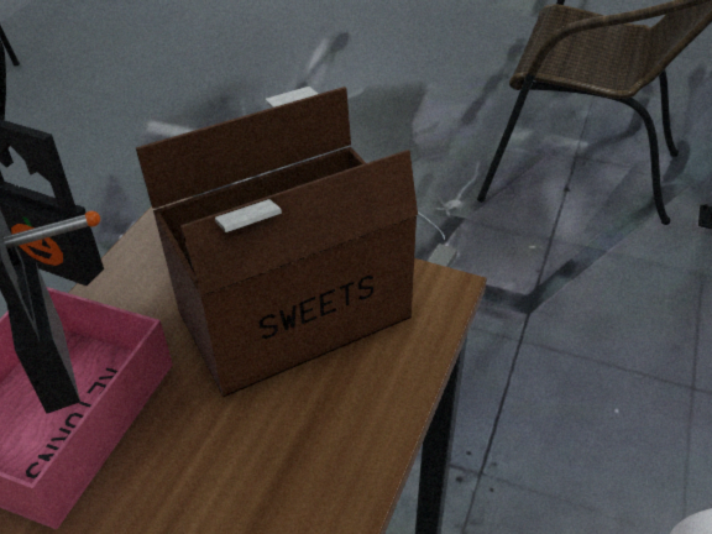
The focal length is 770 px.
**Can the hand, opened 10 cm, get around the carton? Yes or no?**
no

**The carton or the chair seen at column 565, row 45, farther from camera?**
the chair

